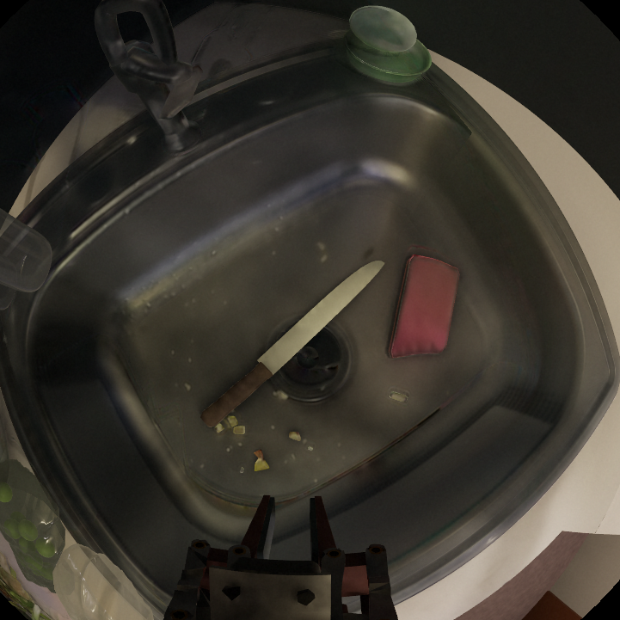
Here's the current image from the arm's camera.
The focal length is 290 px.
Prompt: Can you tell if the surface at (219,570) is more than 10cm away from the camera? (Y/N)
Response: N.

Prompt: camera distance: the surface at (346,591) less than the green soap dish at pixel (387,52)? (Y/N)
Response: Y.

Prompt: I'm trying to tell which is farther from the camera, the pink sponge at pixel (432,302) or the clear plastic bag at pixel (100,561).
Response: My answer is the pink sponge.

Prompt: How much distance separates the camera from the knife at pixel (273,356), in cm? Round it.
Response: 34cm, roughly.

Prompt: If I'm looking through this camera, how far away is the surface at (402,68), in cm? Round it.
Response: 24cm, roughly.

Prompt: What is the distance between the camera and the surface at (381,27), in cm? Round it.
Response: Roughly 19cm.

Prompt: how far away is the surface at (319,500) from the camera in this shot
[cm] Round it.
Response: Looks like 15cm.

